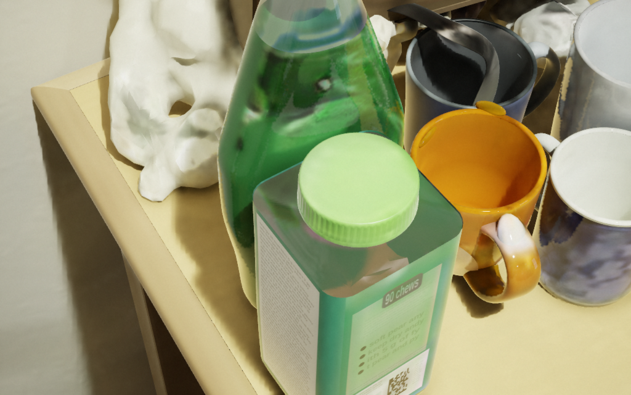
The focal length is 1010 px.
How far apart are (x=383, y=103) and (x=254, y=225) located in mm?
97

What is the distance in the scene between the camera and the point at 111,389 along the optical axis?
1.187 m

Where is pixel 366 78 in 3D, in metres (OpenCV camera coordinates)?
(0.027, -0.062, 0.524)

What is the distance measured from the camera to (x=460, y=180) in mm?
701

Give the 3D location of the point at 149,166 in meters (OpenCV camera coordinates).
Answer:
(-0.120, -0.022, 0.729)

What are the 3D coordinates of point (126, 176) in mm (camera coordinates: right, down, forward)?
(-139, -15, 744)

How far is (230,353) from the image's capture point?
0.651 metres

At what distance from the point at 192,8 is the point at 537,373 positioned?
331 millimetres

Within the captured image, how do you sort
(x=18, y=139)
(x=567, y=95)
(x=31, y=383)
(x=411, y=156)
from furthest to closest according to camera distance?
(x=31, y=383) > (x=18, y=139) > (x=567, y=95) > (x=411, y=156)

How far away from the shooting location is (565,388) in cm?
63.4

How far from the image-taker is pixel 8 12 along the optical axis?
0.749m

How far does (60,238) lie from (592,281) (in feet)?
1.704

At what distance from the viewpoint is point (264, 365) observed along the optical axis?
0.645 meters

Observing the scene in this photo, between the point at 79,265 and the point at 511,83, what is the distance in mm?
486

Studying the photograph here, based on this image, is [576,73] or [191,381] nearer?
[576,73]

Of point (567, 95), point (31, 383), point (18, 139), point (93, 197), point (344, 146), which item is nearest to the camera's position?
point (344, 146)

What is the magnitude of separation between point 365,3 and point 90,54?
0.258 metres

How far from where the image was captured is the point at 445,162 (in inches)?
27.03

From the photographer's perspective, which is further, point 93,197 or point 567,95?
point 93,197

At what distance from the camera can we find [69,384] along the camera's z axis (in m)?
1.133

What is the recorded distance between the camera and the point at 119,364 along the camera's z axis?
115.9 cm

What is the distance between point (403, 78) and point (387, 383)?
30.5 centimetres

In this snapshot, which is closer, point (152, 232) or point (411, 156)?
point (411, 156)
